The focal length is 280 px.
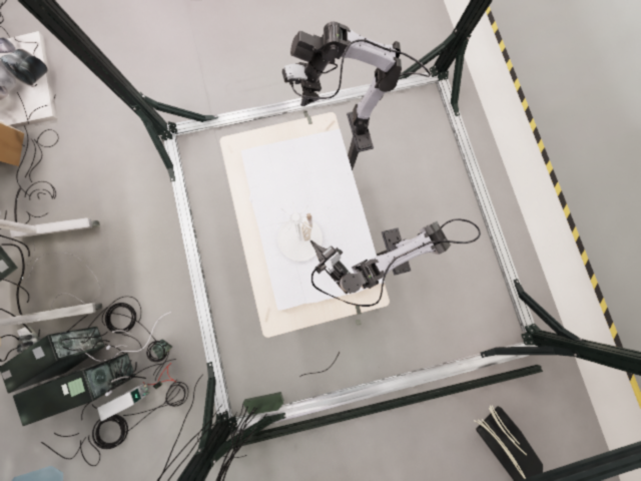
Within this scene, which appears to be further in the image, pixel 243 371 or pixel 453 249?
pixel 453 249

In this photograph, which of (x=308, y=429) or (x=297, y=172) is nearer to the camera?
(x=297, y=172)

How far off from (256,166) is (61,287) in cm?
165.2

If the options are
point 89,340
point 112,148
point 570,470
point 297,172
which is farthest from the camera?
point 112,148

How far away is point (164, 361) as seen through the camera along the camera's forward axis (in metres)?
1.791

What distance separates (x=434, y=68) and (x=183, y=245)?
2.260 m

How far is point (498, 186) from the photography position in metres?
2.039

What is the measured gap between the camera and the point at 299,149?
4.415 feet

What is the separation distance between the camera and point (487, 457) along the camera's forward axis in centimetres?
177.0

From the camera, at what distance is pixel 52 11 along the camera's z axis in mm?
1092

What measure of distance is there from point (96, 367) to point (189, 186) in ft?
3.965

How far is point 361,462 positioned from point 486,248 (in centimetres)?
165.6

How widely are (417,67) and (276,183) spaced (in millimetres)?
1518

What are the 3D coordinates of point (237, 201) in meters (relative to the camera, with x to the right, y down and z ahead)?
(-0.397, -0.185, 1.320)

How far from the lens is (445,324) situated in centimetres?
188.3

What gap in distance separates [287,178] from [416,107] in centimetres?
139.2

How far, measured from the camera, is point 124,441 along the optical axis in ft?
5.631

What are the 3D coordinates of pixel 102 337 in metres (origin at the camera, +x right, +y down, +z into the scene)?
(-1.426, 0.633, 1.800)

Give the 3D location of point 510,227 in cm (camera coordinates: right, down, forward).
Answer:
(137.8, -9.1, 199.6)

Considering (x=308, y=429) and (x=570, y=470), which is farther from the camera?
(x=308, y=429)

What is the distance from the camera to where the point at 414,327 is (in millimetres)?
1873

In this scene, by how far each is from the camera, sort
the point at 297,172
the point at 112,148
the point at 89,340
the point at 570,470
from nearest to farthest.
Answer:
the point at 570,470 → the point at 297,172 → the point at 89,340 → the point at 112,148

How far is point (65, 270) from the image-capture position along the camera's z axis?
6.083 ft
